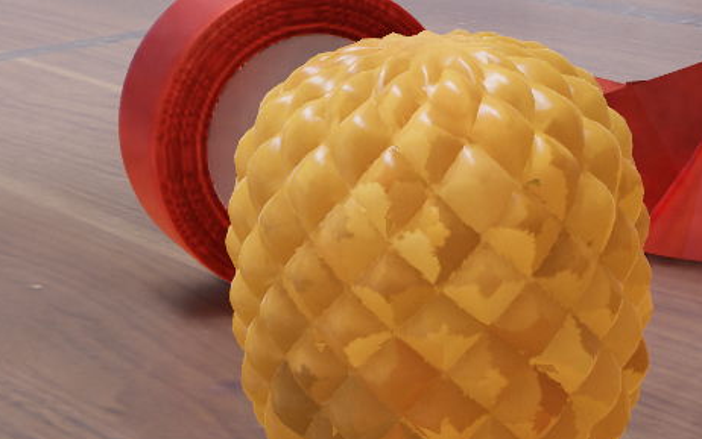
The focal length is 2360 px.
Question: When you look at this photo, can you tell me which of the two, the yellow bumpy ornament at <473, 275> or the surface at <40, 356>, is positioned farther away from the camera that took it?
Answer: surface at <40, 356>

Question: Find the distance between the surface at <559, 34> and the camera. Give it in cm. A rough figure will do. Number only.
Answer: 102

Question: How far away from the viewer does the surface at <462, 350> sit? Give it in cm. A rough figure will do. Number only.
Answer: 45

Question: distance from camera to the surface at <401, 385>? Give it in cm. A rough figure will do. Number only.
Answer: 45

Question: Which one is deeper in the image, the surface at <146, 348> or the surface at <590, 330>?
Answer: surface at <146, 348>

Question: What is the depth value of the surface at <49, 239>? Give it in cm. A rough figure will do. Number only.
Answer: 73

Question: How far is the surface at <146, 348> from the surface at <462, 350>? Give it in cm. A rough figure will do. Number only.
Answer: 18

